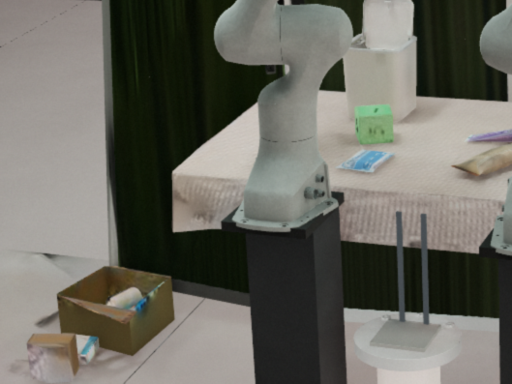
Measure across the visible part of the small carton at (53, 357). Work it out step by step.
Physical size ≈ 12.5 cm
Edge pixels: (28, 359), (78, 356)
Size in pixels = √((78 − 28)² + (359 − 356)²) = 50 px
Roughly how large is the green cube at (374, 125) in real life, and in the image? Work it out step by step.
Physical size ≈ 8.7 cm
Edge pixels: (373, 105), (375, 144)
Size in pixels = √((375 − 373)² + (144 − 105)²) = 39 px
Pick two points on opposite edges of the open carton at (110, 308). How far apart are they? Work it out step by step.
Physical size ≈ 31.9 cm
Edge pixels: (57, 298), (173, 320)
Size in pixels = √((173 − 57)² + (320 − 298)²) = 118 px
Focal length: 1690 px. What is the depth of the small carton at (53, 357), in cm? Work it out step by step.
Depth = focal length × physical size / size in pixels = 1690 × 12.5 / 50 = 422.5 cm
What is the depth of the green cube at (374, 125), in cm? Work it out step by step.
Depth = focal length × physical size / size in pixels = 1690 × 8.7 / 39 = 377.0 cm
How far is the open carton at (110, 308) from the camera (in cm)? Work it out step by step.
Depth = focal length × physical size / size in pixels = 1690 × 31.9 / 118 = 456.9 cm
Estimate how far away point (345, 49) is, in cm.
311.5
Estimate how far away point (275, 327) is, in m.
3.288
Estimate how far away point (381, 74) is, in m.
3.686
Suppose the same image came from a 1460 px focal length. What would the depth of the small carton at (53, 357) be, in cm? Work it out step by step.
Depth = focal length × physical size / size in pixels = 1460 × 12.5 / 50 = 365.0 cm
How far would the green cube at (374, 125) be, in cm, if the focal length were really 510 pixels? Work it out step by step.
Depth = focal length × physical size / size in pixels = 510 × 8.7 / 39 = 113.8 cm
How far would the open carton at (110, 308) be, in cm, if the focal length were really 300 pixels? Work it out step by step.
Depth = focal length × physical size / size in pixels = 300 × 31.9 / 118 = 81.1 cm
